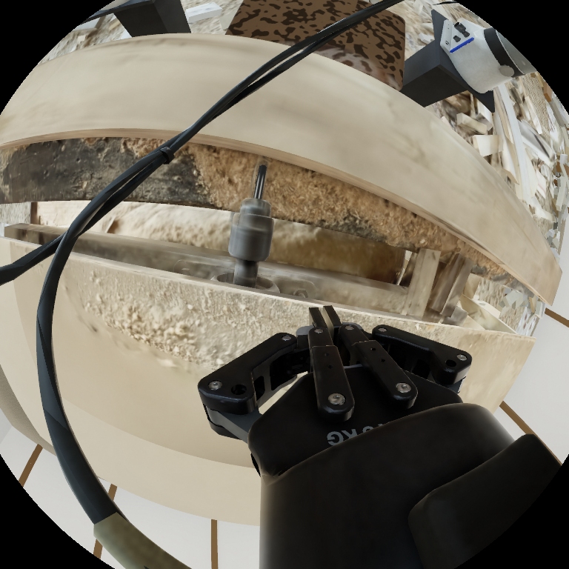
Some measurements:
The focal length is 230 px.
Prompt: depth check: the long wood offcut @ (507, 154) vs the spot at pixel (473, 190), which is farther
Reply in plain English.
Response: The long wood offcut @ (507, 154) is farther.

Prompt: Check whether the distance from the camera to the grey drill chuck @ (253, 215) is below 10 centimetres. Return a boolean.
Response: False

Prompt: How far is the short wood offcut @ (493, 144) from where the picture was taken? Reply in plain English.
Response: Around 59.8 centimetres.

Prompt: Now determine: the spot at pixel (241, 253) or the spot at pixel (223, 424), which is farther from the camera? Reply in plain English.
Response: The more distant is the spot at pixel (241, 253).

Prompt: What's the range from the camera to the spot at pixel (270, 118)? Reply in plain English.
Response: The camera is 21.1 centimetres from the spot at pixel (270, 118).

Prompt: Give me the depth of the spot at pixel (247, 361). Reply in plain English.
Response: The camera is 9.6 centimetres from the spot at pixel (247, 361).

Prompt: What's the distance between the long wood offcut @ (507, 154) and the short wood offcut @ (493, 144)? Reply in plain English.
Response: About 12.8 centimetres, straight-line.

Prompt: Find the depth of the spot at pixel (290, 396). Reply in plain English.
Response: Roughly 7.8 centimetres.

